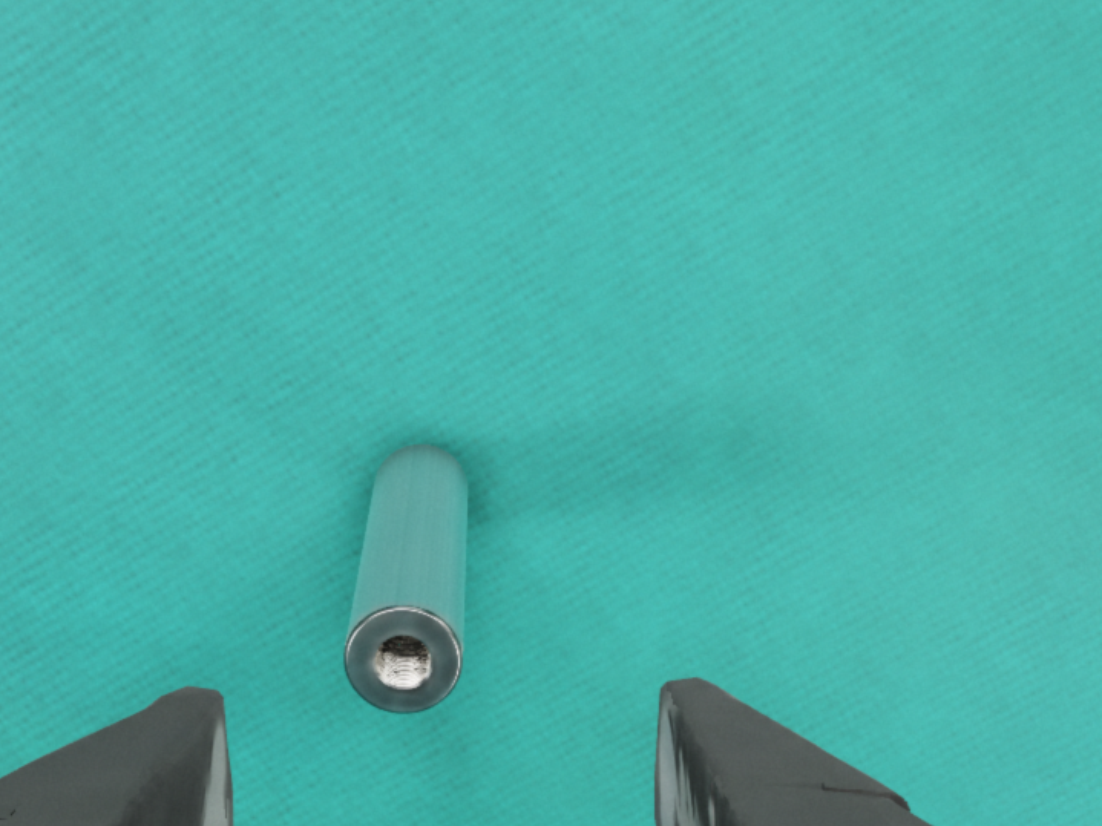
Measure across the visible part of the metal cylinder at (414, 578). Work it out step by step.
True size: about 1.2 cm
Endpoints: (357, 576), (464, 581)
Size in the image = sqrt((464 - 357)^2 + (581 - 576)^2) = 107 px
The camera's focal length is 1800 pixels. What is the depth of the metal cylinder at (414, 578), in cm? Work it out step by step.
Distance = focal length * true size / size in the image = 1800 * 1.2 / 107 = 20.2 cm
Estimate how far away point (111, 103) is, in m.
0.216
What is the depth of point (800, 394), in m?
0.229
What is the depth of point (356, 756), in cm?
24.6
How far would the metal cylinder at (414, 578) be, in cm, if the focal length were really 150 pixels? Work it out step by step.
Distance = focal length * true size / size in the image = 150 * 1.2 / 107 = 1.7 cm
